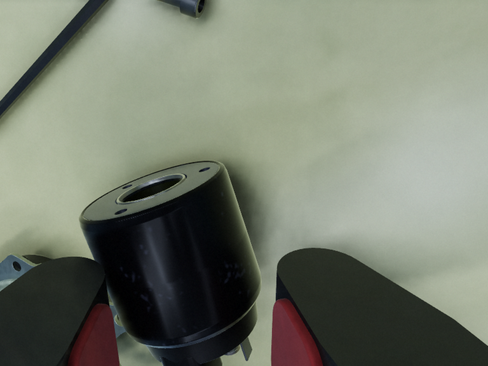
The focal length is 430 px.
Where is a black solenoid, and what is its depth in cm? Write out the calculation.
Location: (201, 243)
Endpoints: (110, 296), (252, 249)
Apparent span = √((252 - 110)² + (296 - 249)²) = 150 px
True span ≈ 4.8 cm
Distance = focal length × true span / apparent span = 430 × 4.8 / 150 = 13.8 cm
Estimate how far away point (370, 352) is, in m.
0.094
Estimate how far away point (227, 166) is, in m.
0.161
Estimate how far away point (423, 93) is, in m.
0.130
